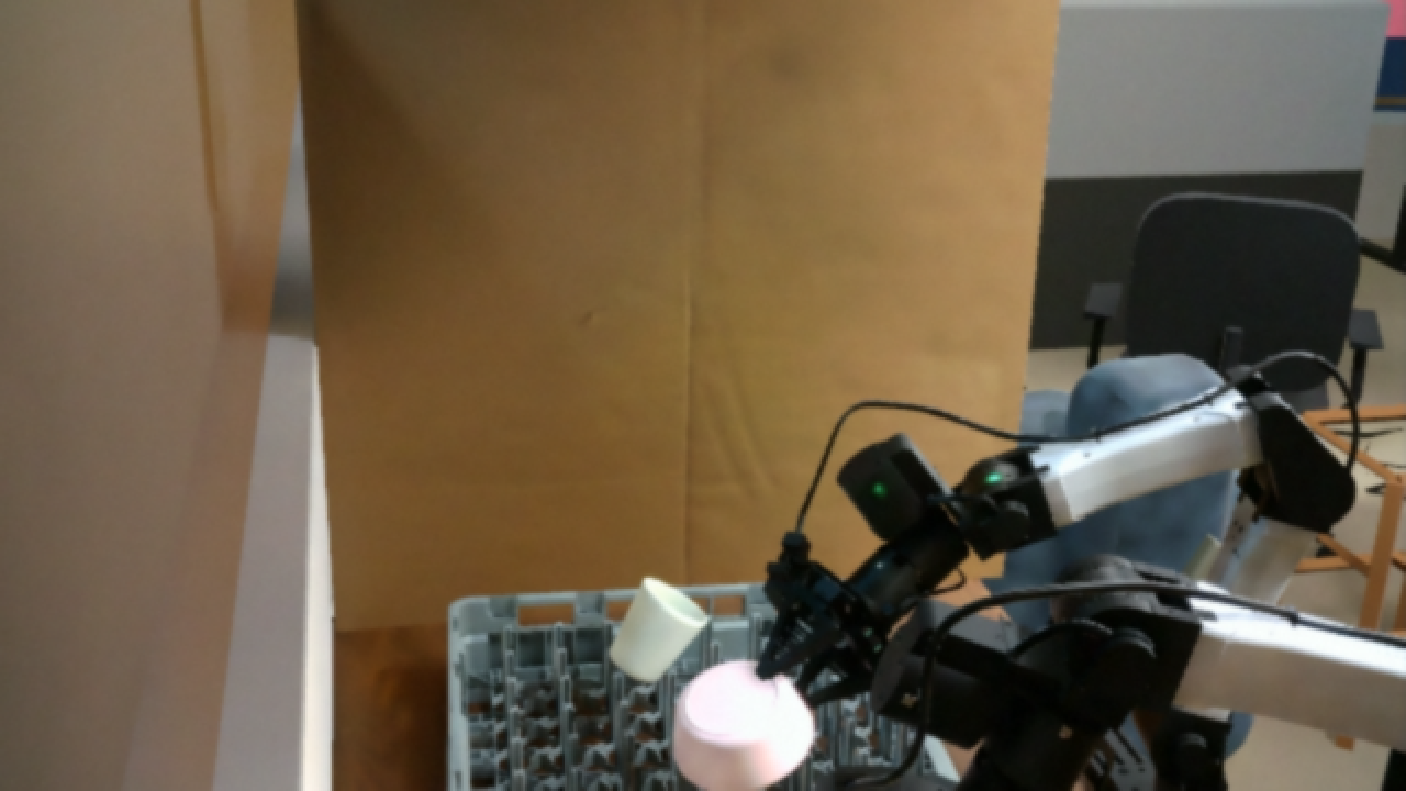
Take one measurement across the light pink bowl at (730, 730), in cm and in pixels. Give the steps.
Physical size ≈ 11.4 cm
Edge pixels: (674, 726), (812, 726)
Apparent size = 812 - 674 = 138 px
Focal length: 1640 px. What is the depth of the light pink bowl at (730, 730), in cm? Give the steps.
Distance = focal length × physical size / apparent size = 1640 × 11.4 / 138 = 135.5 cm
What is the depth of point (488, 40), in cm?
166.7
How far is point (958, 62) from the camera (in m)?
1.781
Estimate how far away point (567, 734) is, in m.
1.524
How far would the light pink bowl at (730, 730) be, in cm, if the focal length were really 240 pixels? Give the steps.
Distance = focal length × physical size / apparent size = 240 × 11.4 / 138 = 19.8 cm
